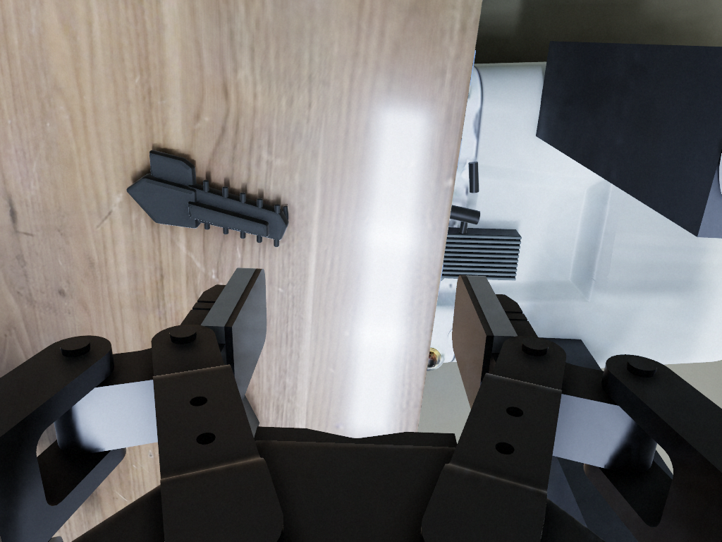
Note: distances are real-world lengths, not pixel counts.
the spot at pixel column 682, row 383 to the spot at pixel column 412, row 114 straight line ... 347 millimeters
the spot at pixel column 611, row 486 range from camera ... 106 millimeters
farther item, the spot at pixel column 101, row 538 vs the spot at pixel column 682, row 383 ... the spot at pixel column 682, row 383
